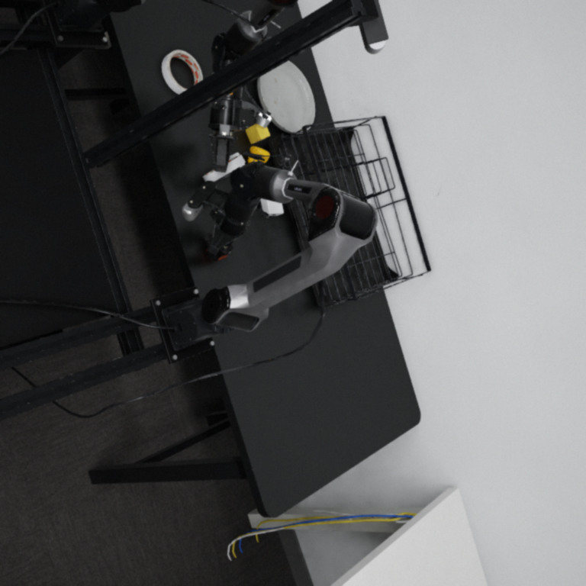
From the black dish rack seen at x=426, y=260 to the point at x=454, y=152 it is 0.9 feet.
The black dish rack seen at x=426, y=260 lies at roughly 6.1 feet from the camera.
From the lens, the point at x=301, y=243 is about 5.7 feet away.
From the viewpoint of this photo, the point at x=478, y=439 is 6.3 feet away.
